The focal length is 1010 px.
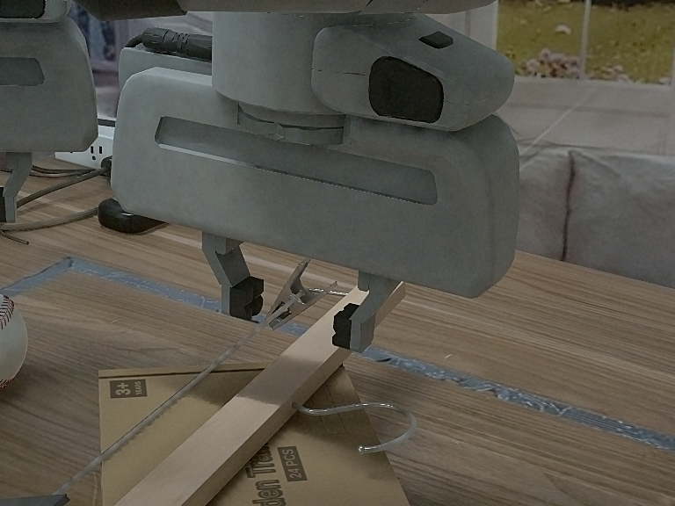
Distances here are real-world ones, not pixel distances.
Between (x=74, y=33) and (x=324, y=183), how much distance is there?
196mm

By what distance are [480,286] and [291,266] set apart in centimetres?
47.0

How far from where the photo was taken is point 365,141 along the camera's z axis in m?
0.42

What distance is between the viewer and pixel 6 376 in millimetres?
642

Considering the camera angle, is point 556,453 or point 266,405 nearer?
point 266,405

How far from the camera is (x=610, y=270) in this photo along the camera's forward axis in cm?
93.8

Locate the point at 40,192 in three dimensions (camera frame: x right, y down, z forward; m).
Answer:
(-0.285, -0.058, 0.975)

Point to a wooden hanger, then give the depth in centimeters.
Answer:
[183, 473], 46.8 centimeters

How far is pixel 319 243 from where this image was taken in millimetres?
460

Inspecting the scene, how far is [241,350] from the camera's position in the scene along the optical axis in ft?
2.44

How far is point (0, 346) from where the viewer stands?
24.78 inches

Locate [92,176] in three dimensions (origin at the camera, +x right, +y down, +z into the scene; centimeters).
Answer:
(-24.5, -7.7, 101.4)

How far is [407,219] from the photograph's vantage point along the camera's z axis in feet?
1.43

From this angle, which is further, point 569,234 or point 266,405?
point 569,234

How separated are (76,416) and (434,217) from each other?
1.057 feet

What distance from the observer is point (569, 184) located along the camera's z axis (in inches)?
36.19

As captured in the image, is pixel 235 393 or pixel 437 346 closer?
pixel 235 393

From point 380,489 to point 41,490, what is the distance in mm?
207
